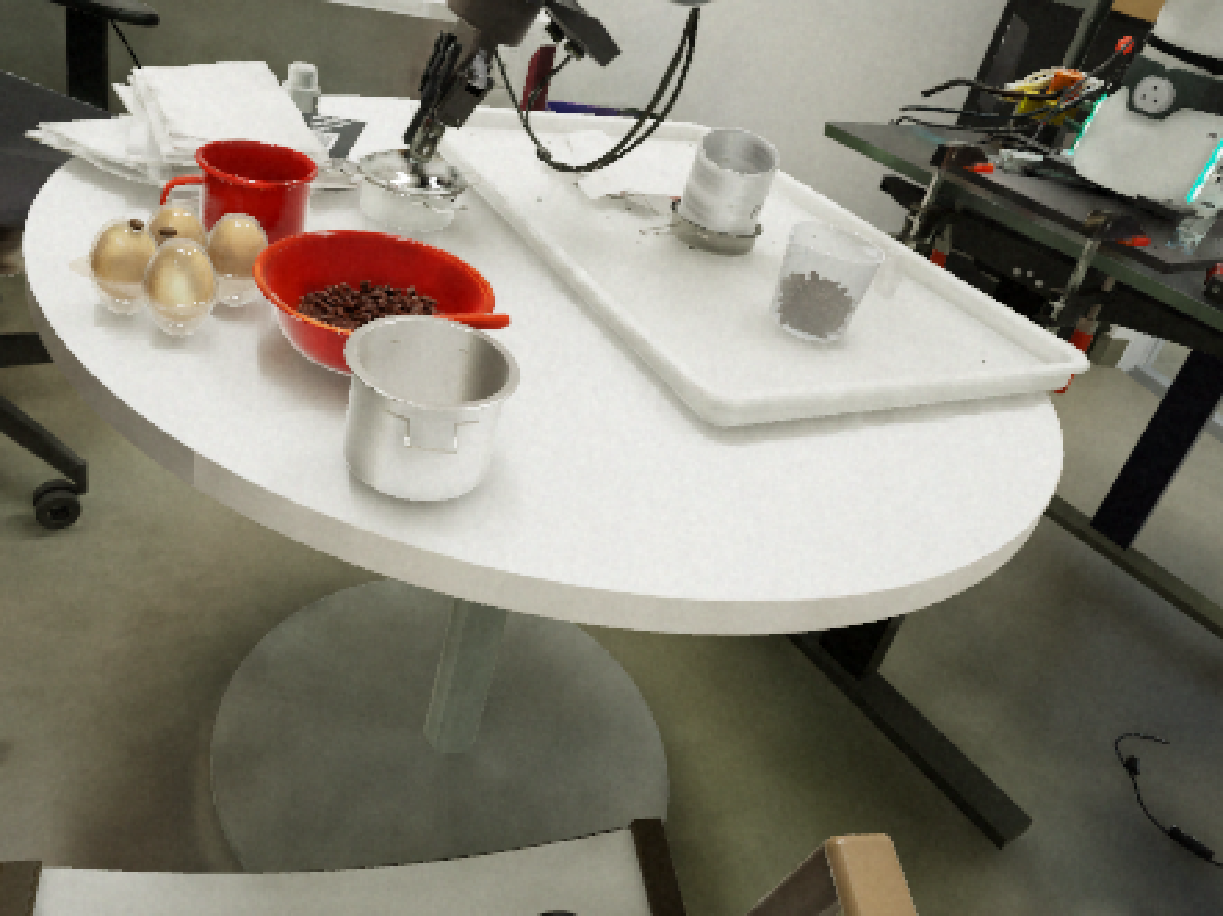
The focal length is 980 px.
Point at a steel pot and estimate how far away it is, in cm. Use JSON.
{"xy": [446, 419], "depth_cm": 53.3}
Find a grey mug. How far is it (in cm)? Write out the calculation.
Pixel: (737, 161)
Edge pixels: (713, 229), (746, 130)
Size in the image = sqrt((746 - 713)^2 + (229 - 130)^2) = 104 px
Physical size: about 10.8 cm
Distance from the camera = focal length * physical size / size in the image = 980 * 10.8 / 104 = 101.8 cm
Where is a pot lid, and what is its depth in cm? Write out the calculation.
Pixel: (399, 172)
Edge pixels: (368, 155), (459, 185)
Size in the image = sqrt((459 - 368)^2 + (185 - 155)^2) = 96 px
Physical size: about 8.9 cm
Distance from the camera = focal length * physical size / size in the image = 980 * 8.9 / 96 = 90.9 cm
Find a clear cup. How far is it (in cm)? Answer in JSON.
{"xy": [834, 294], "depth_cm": 82.9}
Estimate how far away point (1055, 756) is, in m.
1.500
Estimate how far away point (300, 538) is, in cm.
55.0
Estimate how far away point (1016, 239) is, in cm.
117.3
